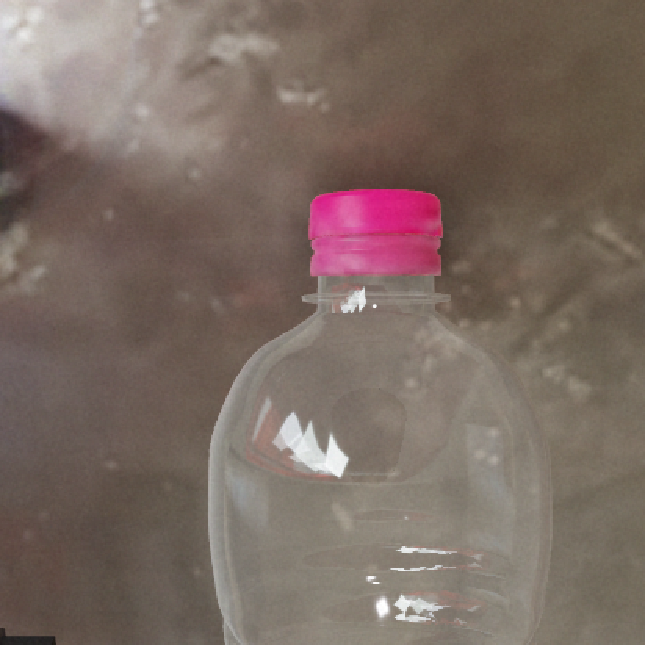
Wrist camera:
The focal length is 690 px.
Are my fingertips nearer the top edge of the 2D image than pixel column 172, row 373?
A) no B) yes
A)
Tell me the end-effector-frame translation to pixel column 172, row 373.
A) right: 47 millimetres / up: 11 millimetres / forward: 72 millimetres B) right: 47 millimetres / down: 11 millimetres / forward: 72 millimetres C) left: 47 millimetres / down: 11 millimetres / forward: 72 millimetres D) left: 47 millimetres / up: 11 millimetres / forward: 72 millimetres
D)
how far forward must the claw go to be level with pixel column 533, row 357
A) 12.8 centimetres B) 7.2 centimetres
B)
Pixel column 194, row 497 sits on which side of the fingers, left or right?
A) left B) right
A)
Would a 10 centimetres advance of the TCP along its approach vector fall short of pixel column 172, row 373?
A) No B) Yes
A)
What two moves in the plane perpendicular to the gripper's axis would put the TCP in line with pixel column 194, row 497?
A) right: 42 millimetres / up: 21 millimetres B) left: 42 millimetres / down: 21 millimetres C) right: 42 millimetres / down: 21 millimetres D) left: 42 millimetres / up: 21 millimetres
B)
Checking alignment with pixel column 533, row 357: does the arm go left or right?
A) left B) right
B)
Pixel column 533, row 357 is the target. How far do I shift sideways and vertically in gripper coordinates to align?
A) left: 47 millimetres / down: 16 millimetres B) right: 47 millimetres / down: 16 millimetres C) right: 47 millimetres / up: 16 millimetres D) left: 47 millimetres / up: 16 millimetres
C)
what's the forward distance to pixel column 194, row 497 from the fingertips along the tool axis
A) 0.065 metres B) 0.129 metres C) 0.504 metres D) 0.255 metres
A)
